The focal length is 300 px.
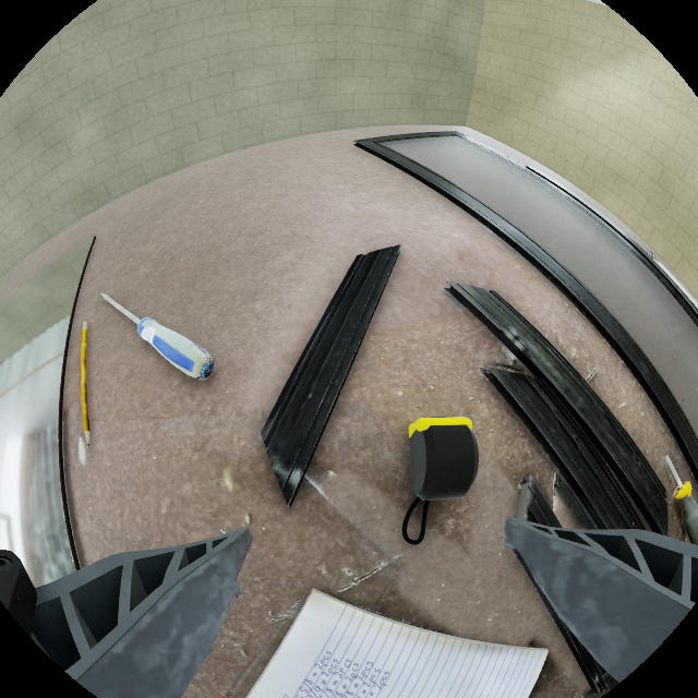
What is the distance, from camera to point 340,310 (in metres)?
0.29

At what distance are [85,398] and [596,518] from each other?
0.53 meters

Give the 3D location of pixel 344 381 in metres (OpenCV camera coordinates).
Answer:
(-0.004, 0.028, 0.257)

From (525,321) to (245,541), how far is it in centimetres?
32.3

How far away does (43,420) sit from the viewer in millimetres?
211

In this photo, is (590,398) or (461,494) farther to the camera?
(590,398)

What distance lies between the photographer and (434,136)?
63.8cm

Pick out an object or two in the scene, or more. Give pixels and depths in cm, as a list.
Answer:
- blue grey screwdriver (169, 343): 24.6 cm
- black yellow tape measure (447, 459): 16.6 cm
- yellow pencil (85, 409): 22.5 cm
- short black profile (291, 455): 21.0 cm
- long dark profile (528, 339): 27.2 cm

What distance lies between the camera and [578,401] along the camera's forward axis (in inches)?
9.08

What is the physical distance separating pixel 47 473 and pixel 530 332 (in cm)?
55.1

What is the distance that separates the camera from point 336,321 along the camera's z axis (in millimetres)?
280

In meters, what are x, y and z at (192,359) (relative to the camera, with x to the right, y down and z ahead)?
(-0.138, 0.009, 0.237)

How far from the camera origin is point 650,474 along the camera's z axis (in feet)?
0.59

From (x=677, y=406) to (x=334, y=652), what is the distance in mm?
483

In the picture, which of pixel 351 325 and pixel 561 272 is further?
pixel 561 272

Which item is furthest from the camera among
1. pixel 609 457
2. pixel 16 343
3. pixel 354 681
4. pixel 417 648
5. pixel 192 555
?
pixel 16 343

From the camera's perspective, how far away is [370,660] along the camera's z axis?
12.0 cm

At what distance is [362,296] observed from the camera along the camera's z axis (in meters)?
0.30
